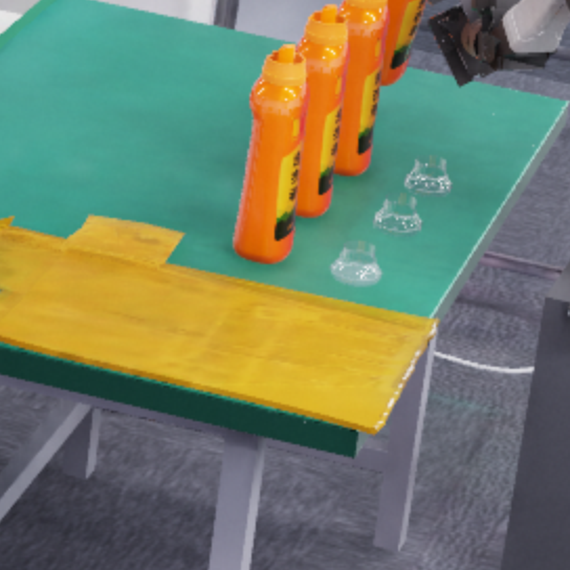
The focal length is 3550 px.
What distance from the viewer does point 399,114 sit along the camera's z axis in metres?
5.025

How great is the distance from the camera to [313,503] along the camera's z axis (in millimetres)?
5517

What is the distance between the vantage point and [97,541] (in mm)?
5322

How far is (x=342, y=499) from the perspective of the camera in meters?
5.542

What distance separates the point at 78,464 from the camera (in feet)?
18.021

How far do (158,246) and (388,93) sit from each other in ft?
2.336

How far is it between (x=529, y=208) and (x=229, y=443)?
2593mm

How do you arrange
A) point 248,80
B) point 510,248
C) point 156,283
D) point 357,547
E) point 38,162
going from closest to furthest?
point 156,283 < point 38,162 < point 248,80 < point 357,547 < point 510,248

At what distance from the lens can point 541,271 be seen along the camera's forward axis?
609.4 cm

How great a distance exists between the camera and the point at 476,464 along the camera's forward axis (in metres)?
5.711

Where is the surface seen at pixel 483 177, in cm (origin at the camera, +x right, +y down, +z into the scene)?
(27.0, -14.7, 484.7)

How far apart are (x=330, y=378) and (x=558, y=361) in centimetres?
32.9

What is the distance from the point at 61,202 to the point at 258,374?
53.1cm

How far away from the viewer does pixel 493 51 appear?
4553mm

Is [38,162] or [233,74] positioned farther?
[233,74]

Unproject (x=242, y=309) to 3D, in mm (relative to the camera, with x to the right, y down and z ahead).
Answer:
(-52, 29, 4345)

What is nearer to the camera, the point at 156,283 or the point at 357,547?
the point at 156,283
